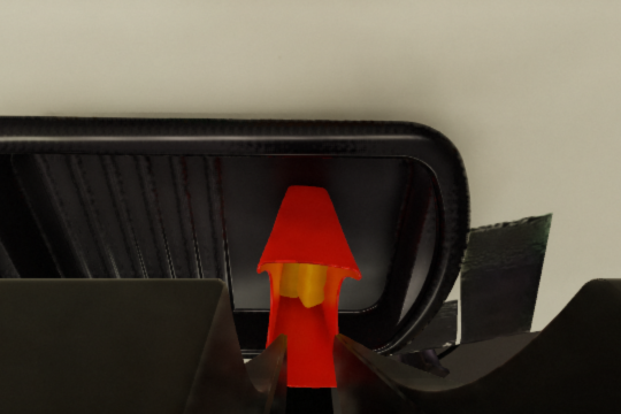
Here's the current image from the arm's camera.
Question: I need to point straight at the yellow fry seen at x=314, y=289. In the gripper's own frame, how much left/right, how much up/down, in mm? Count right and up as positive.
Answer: (5, -13)

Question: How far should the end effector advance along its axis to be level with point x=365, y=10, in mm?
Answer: 76

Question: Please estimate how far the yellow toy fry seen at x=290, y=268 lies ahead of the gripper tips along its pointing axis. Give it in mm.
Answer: 49

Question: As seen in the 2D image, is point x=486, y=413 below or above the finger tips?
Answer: below

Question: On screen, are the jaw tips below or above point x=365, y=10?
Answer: below

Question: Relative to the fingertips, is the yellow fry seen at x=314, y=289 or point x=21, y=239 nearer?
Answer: yellow fry seen at x=314, y=289

